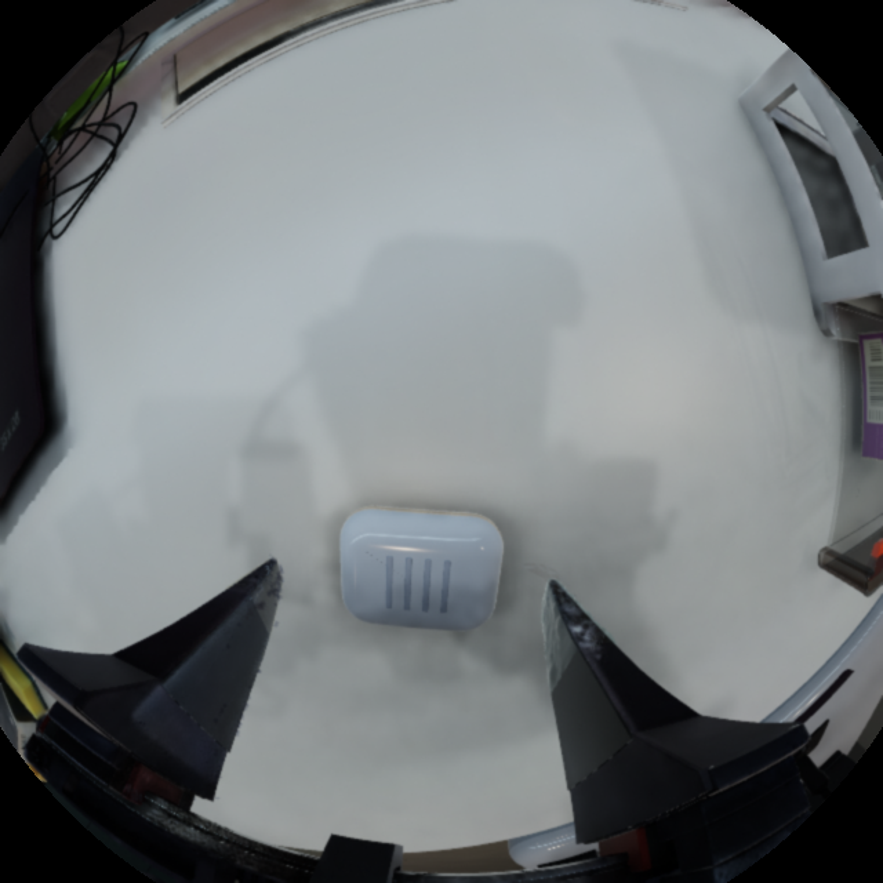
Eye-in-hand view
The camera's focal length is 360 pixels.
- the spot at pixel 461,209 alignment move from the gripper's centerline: 0.6 inches right, 4.5 inches up
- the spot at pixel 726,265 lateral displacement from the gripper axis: 5.4 inches right
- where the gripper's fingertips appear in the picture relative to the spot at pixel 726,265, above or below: below
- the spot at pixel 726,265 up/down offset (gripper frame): 4.3 inches up
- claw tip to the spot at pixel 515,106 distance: 7.7 inches
